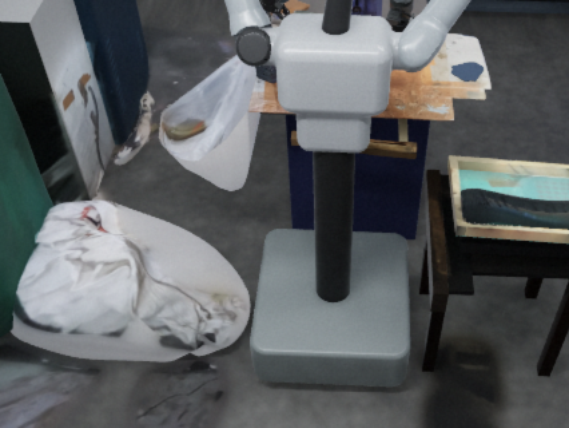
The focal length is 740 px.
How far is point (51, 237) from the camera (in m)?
3.078
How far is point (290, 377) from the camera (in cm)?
267.9
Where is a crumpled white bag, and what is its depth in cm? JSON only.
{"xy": [92, 308], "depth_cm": 276.2}
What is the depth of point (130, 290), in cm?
275.9
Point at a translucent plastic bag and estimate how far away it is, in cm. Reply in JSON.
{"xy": [210, 155], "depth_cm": 261.6}
